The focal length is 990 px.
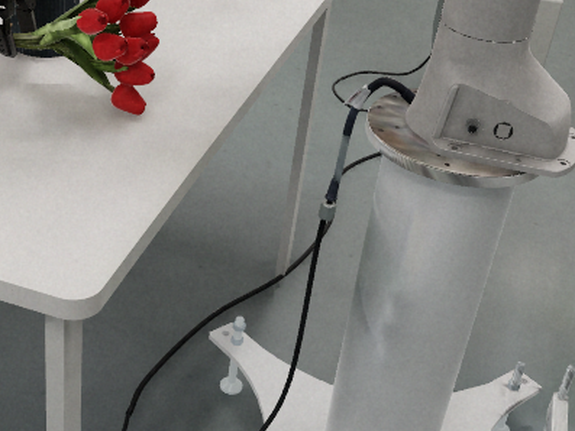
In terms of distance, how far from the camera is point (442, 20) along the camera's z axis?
1.229m

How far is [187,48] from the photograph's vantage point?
4.659ft

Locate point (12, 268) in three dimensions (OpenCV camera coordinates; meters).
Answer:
(-0.266, 0.051, 0.941)

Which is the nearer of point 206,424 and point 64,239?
point 64,239

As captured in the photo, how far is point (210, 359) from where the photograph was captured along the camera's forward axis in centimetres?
199.0

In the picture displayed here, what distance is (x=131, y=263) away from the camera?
3.290 feet

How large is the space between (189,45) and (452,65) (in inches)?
15.89

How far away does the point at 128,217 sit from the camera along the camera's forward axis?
1039mm

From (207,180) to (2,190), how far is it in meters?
1.524

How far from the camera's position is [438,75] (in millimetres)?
1242

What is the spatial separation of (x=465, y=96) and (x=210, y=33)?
433mm

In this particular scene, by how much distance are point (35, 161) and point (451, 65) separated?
51.1 cm

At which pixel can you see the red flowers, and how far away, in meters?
(83, 35), 1.175 meters

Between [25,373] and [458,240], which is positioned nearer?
[458,240]

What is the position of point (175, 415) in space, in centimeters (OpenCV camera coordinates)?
(-20.9, 37.7, 184.4)

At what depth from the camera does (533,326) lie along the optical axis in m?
2.228

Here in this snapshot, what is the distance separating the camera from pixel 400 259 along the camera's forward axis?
1.341m

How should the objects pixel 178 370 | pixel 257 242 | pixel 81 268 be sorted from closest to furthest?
pixel 81 268 < pixel 178 370 < pixel 257 242
